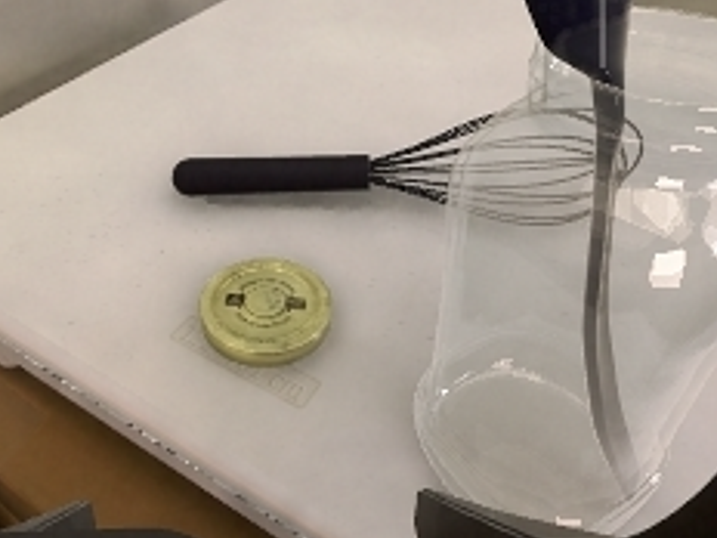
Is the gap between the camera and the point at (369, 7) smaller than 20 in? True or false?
False.

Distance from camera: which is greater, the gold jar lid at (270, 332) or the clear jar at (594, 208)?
The gold jar lid is more distant.

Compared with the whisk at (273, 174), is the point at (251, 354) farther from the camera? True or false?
False.

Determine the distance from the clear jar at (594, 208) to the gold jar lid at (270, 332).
7 in

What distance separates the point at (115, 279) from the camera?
Looks like 13 in.

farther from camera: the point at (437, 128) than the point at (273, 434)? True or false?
True.

